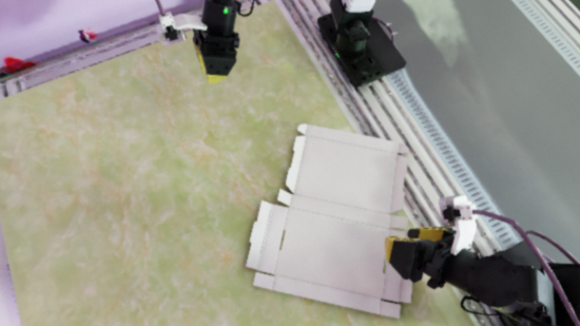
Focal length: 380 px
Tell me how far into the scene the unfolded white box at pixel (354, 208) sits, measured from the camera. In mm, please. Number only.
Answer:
748
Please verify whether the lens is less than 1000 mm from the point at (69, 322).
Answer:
Yes
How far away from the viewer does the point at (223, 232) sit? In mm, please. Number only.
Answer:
728
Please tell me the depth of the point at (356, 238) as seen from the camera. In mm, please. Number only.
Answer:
727
